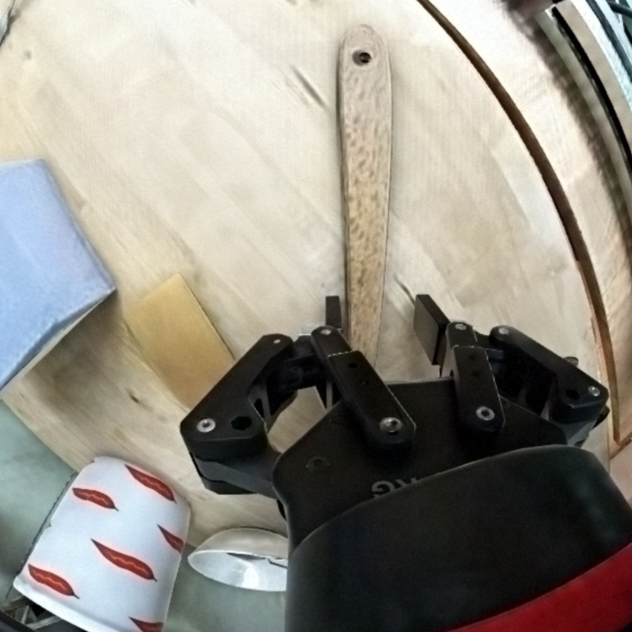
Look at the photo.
**Question:** Assess if the point at [213, 505] is at a larger distance from the camera than the point at [243, 326].
**Answer:** Yes

**Question:** Assess if the point at [106, 570] is at a larger distance from the camera than the point at [458, 377].
**Answer:** Yes

**Question:** Assess if the white container at [119, 588] is at a larger distance from the camera than the point at [335, 419].
**Answer:** Yes

